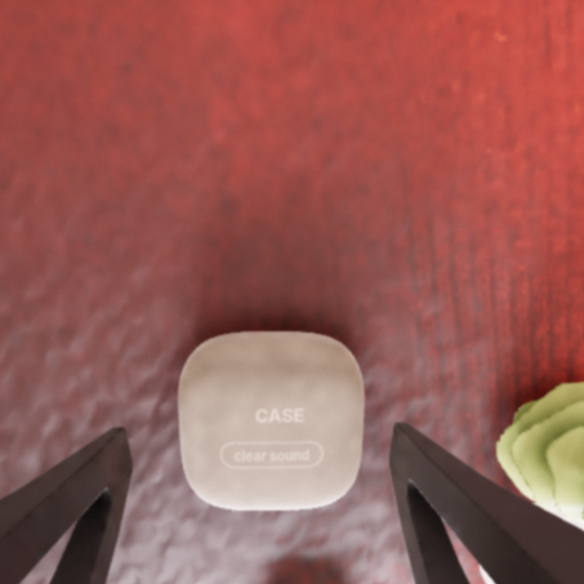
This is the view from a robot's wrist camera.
Q1. How far does the camera sit from the small rounded case at 276,427?
A1. 10.4 centimeters

Q2. What distance separates point 316,348 from the camera?
A2. 10.6 centimeters

Q3. Where along the depth axis is the green swirled ornament at 553,467, counting from the camera?
A3. 10.9 centimeters

Q4. Give the depth of point 263,493 relative to the camera.
A4. 10.8 centimeters

Q5. is point 212,397 further away than 20 centimeters from cam
A5. no

Q6. Work out how far point 208,383 is from the camera's viewpoint.
A6. 10.3 centimeters

